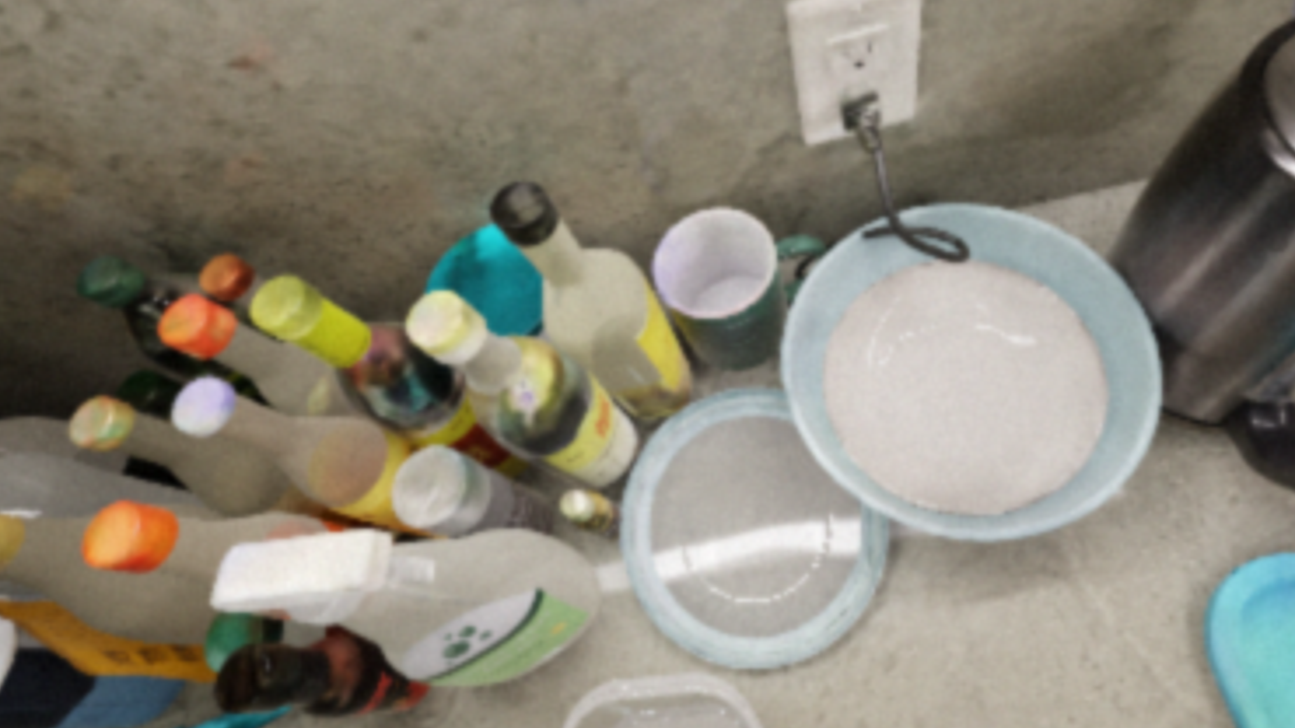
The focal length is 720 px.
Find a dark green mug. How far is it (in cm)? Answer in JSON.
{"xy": [726, 316], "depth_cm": 48.3}
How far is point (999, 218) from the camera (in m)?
0.484
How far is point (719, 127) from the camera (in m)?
0.459
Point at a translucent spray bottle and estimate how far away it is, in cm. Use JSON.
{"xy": [544, 603], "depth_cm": 42.6}
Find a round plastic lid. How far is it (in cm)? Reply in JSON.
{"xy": [712, 561], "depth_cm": 50.8}
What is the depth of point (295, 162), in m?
0.437
